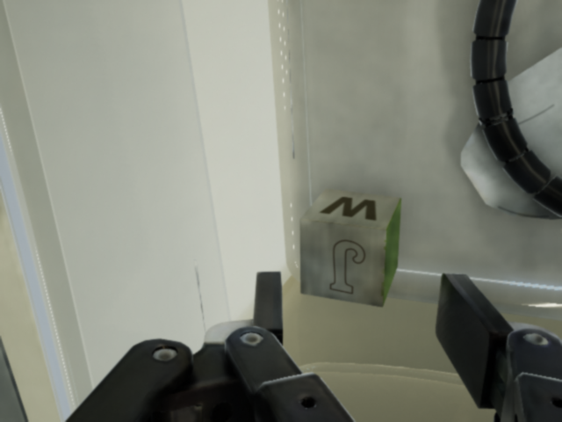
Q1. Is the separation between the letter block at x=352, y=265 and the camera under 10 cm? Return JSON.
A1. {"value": false}

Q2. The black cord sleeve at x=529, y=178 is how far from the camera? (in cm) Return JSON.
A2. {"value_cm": 17.3}

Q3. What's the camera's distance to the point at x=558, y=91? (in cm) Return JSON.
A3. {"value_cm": 16.6}

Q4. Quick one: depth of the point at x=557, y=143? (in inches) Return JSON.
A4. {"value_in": 6.8}

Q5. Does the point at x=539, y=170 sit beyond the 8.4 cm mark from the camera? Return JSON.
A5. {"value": true}

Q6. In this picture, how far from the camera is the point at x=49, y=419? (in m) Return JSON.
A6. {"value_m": 0.167}

